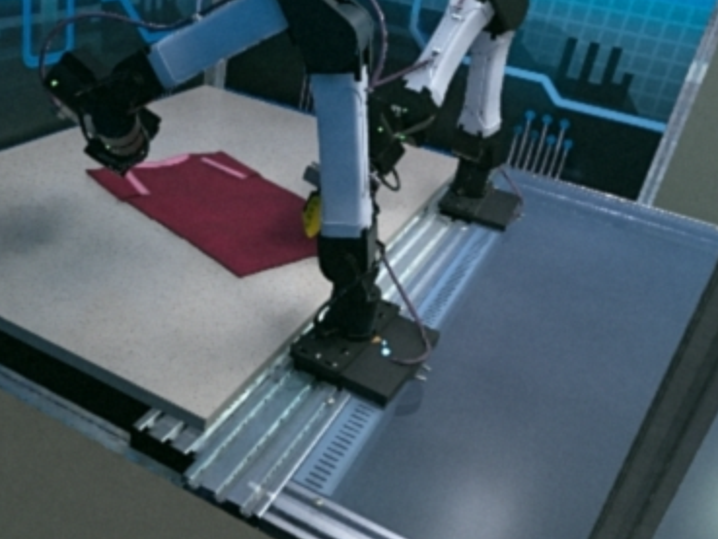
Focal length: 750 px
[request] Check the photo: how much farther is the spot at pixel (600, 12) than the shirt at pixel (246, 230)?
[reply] The gap is 38.6 centimetres.
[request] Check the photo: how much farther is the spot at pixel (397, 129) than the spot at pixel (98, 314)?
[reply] The gap is 25.1 centimetres.
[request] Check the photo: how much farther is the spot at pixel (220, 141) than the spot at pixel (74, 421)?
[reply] The gap is 74.5 centimetres.
